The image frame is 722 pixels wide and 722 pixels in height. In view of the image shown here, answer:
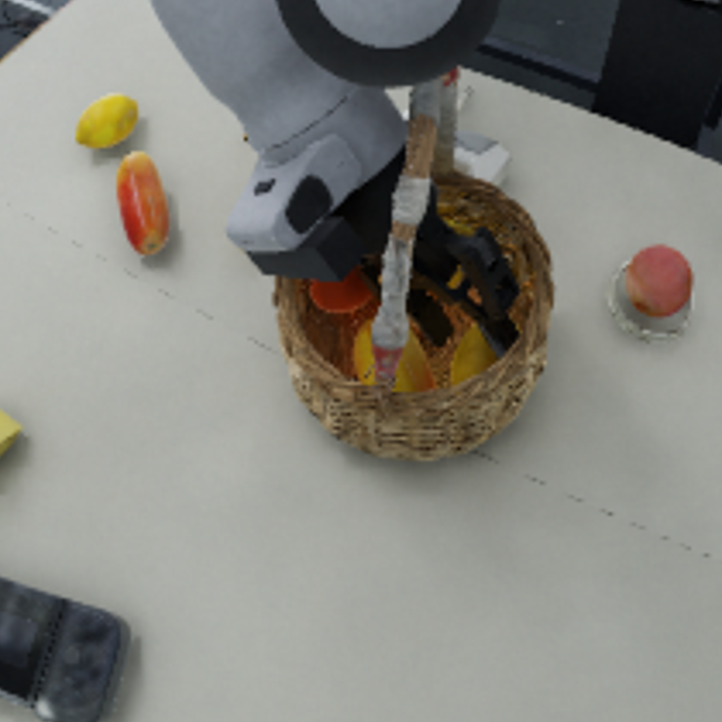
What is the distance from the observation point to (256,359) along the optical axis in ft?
1.793

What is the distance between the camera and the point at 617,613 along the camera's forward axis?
1.493 ft

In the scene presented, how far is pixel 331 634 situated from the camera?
453mm

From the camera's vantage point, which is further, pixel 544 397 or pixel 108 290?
pixel 108 290

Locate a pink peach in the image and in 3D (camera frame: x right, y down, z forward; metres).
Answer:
(654, 293), at (0.241, -0.044, 0.515)

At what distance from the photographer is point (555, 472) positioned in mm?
504

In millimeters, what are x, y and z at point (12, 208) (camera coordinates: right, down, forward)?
(-362, -150, 618)

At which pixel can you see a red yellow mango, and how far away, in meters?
(142, 201), 0.565 meters

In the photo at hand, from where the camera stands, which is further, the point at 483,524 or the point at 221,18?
the point at 483,524

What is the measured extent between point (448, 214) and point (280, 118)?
23.0 cm

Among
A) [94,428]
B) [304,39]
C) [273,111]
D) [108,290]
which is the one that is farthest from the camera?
[108,290]

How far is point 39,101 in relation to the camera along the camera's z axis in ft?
2.264

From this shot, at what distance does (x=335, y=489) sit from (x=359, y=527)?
1.35 inches

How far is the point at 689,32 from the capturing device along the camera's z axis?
625 mm

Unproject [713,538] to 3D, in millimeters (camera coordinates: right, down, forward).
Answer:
(277, 149, 475)

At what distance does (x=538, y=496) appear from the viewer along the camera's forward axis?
0.496m

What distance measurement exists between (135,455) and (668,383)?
0.436 meters

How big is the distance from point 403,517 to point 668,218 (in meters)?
0.379

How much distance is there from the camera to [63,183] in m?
0.631
